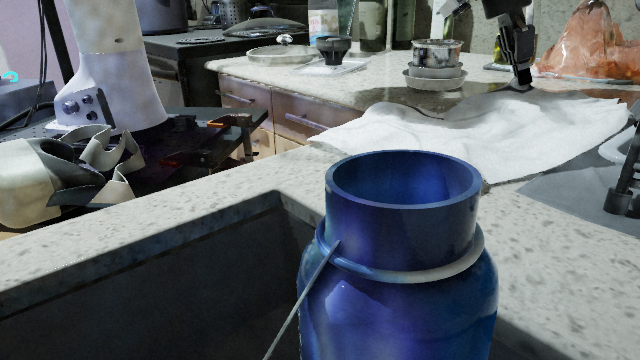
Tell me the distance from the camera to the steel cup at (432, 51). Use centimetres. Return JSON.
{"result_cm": 79.1}
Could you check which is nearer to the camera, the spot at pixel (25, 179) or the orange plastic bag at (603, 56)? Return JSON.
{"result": "spot at pixel (25, 179)"}
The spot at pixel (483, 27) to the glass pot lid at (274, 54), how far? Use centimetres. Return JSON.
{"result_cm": 61.2}
